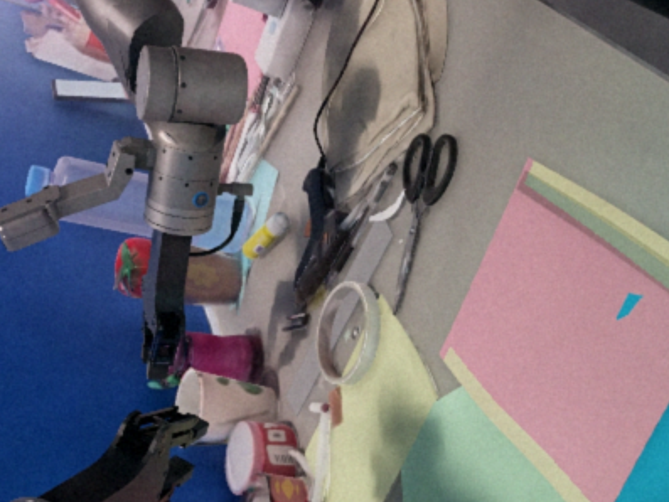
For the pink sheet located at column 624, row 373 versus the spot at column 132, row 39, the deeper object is the spot at column 132, row 39.
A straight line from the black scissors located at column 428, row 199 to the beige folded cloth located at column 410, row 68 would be twelve centimetres long.
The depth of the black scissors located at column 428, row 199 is sixty-four centimetres.
